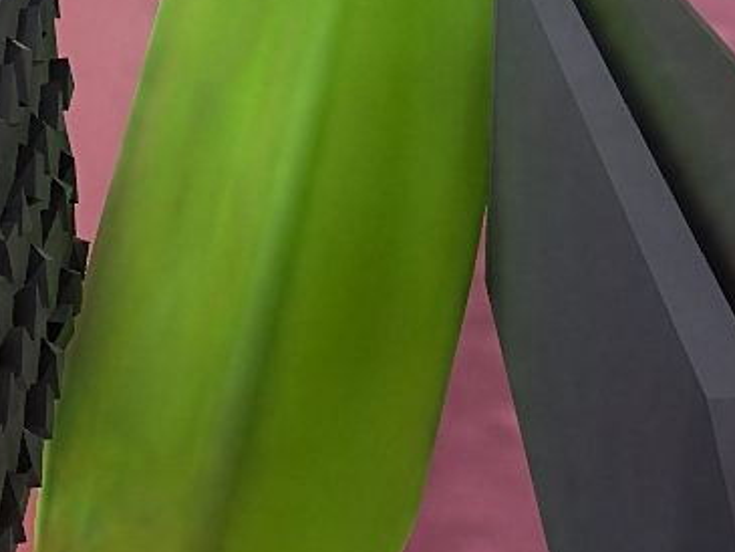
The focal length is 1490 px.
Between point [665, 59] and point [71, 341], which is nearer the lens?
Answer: point [665, 59]
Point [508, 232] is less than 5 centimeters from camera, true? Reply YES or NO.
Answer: NO
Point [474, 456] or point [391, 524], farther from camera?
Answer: point [474, 456]
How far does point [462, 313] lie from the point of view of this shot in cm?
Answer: 9.1
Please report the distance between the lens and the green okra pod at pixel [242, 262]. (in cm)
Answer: 8.4
